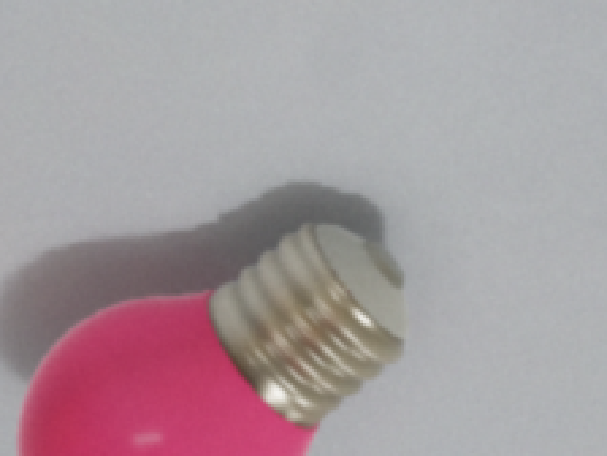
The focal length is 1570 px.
Query: What's the camera's distance to the point at (277,329) (cm)? Roughly is fine.
Result: I'd say 22 cm.
Query: I need the actual distance from the point at (280,278) to the pink light bulb at pixel (182,386), not the on-screen one. Measure in cm. Roughly is fine.
Result: Just about 2 cm.
Query: The point at (277,329) and the point at (153,365): distance (cm)? Roughly is fine.
Result: About 2 cm.
